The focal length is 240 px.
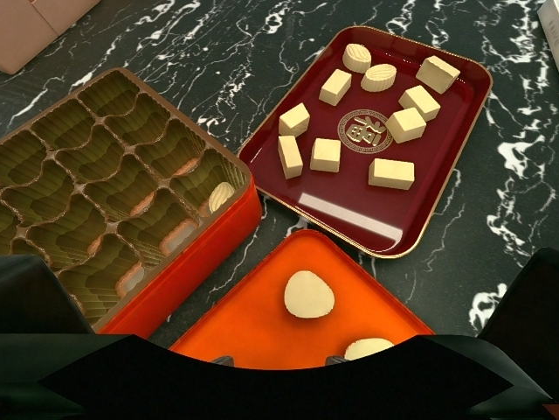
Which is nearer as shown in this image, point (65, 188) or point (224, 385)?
point (224, 385)

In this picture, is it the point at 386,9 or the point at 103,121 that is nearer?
the point at 103,121

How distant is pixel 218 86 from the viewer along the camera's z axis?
28.8 cm

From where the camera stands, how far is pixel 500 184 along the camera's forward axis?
8.77 inches

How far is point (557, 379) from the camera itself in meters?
0.03

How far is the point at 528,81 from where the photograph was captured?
0.876 ft

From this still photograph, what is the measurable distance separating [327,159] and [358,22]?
230 mm

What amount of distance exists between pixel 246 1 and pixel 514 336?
455 mm

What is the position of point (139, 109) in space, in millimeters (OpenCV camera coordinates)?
(-121, -86, 210)

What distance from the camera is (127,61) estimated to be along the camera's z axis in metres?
0.31

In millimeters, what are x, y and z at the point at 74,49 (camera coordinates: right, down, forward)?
(-278, -217, 328)

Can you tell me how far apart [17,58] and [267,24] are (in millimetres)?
325

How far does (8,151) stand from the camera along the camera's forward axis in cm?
19.5

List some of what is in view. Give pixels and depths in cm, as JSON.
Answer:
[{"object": "red chocolate box", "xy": [142, 311], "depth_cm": 15.4}, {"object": "cream oval chocolate", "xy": [358, 56], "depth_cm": 26.9}, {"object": "cream block chocolate", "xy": [443, 80], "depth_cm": 25.4}, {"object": "cream rounded chocolate", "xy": [312, 300], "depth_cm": 17.6}]

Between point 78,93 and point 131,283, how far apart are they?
167 millimetres

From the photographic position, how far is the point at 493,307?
0.18 meters

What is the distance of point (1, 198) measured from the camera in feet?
0.56
